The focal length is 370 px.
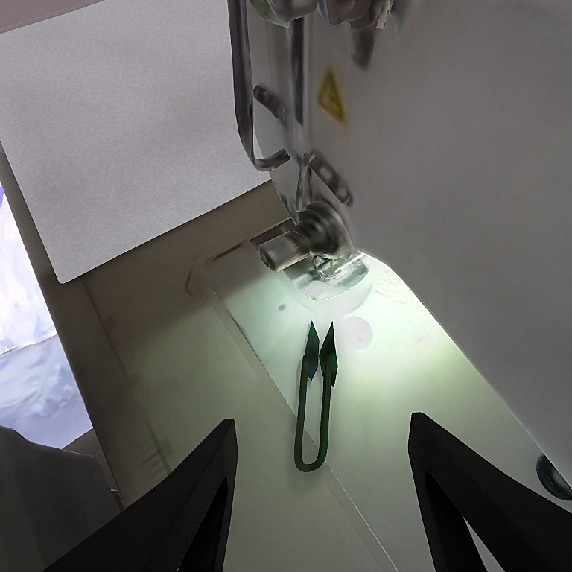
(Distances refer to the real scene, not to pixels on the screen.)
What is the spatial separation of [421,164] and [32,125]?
1.440 ft

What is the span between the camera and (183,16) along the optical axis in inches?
19.43

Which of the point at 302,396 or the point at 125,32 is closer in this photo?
the point at 302,396

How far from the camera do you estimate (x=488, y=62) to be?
0.070m

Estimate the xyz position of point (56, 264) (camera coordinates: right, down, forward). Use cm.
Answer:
(-18.6, -1.7, 30.2)

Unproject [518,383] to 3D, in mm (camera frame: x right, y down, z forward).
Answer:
(64, 27, 103)

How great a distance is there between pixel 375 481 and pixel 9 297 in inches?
41.28

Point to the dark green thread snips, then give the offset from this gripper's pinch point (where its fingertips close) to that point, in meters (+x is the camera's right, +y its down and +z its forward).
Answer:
(327,350), offset (0.018, 0.002, 0.147)

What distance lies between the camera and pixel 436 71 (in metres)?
0.081

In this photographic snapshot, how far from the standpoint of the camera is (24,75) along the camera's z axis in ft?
1.438

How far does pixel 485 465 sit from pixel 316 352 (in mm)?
184

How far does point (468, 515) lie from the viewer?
0.070 m

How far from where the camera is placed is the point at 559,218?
0.072 meters

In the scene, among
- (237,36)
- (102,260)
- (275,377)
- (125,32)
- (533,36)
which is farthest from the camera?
(125,32)

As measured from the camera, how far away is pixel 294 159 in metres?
0.168

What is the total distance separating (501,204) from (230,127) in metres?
0.343

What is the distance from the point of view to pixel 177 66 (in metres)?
0.435

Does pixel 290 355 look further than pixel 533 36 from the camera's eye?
Yes
